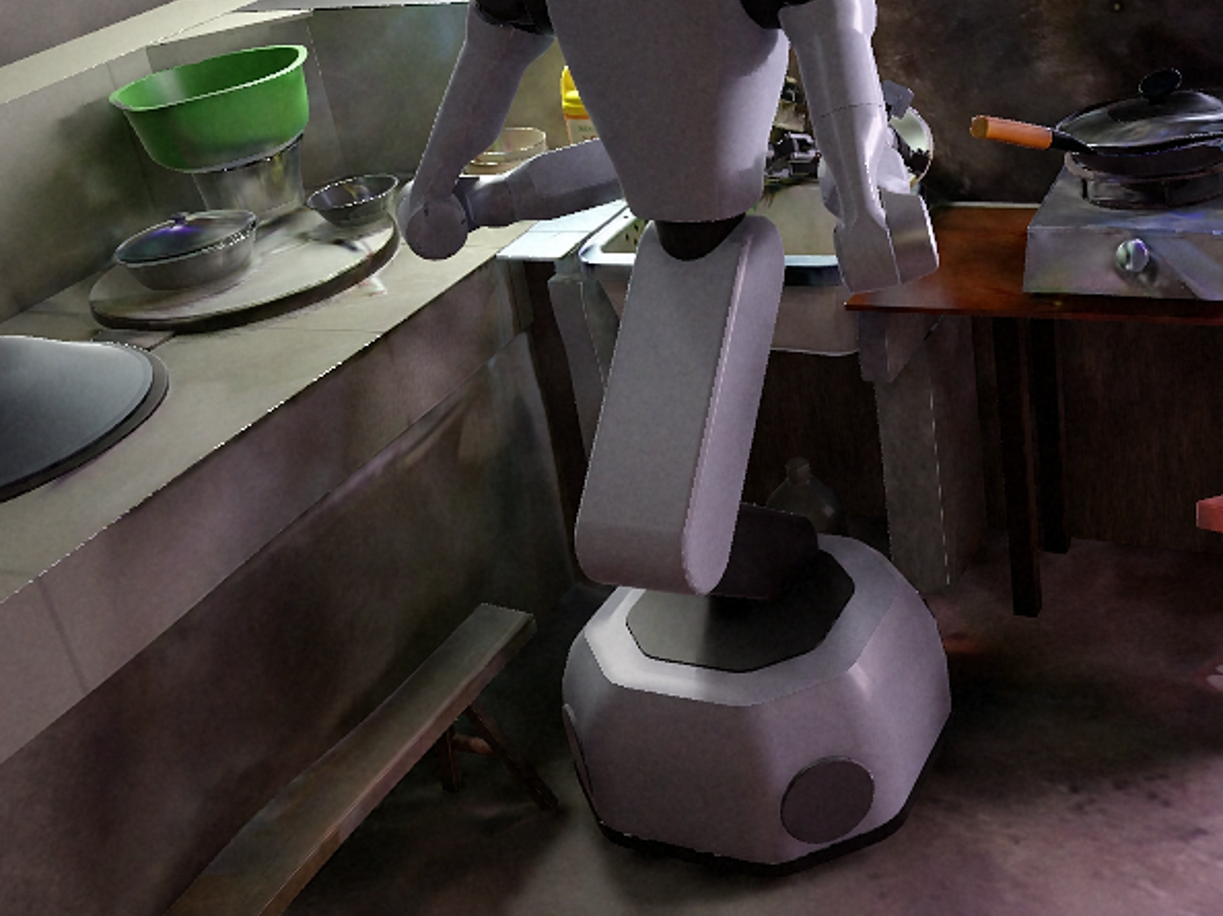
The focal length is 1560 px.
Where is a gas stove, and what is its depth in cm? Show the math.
Position in the image: (1096, 256)
Edges: (1147, 296), (1150, 175)
Span in pixels = sqrt((1150 - 1147)**2 + (296 - 175)**2) = 121 px
Real span ~ 16.8 cm
Distance = focal length * real span / span in pixels = 1560 * 16.8 / 121 = 216.6 cm
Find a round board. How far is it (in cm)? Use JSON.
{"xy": [303, 250], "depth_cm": 267.7}
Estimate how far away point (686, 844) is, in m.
2.205
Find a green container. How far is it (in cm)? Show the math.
Position in the image: (246, 128)
Edges: (136, 133), (306, 91)
Span in pixels = sqrt((306 - 136)**2 + (133 - 91)**2) = 175 px
Real span ~ 30.1 cm
Distance = focal length * real span / span in pixels = 1560 * 30.1 / 175 = 268.3 cm
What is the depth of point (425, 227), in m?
2.126
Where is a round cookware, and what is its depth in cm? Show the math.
Position in the image: (208, 235)
Edges: (117, 247), (254, 219)
Span in pixels = sqrt((254 - 117)**2 + (247 - 219)**2) = 140 px
Real span ~ 23.7 cm
Distance = focal length * real span / span in pixels = 1560 * 23.7 / 140 = 264.1 cm
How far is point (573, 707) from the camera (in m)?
2.286
